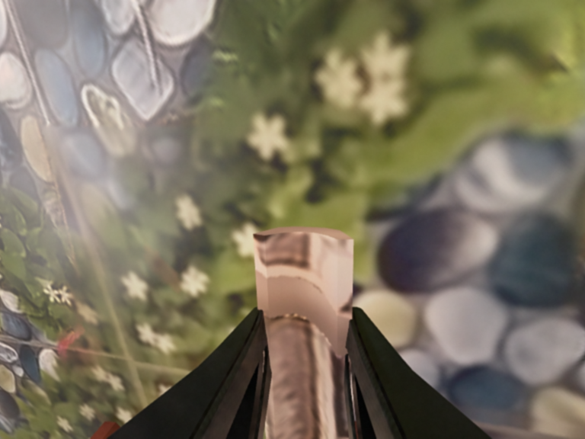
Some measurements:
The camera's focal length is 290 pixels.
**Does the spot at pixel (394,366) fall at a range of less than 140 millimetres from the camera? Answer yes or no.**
Yes

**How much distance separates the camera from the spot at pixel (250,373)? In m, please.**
The z-distance from the camera to the spot at pixel (250,373) is 0.070 metres.

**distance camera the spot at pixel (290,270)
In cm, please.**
In camera coordinates, the spot at pixel (290,270) has a depth of 9.0 centimetres.

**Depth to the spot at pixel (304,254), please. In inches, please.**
Seen from the camera, the spot at pixel (304,254) lies at a depth of 3.5 inches.

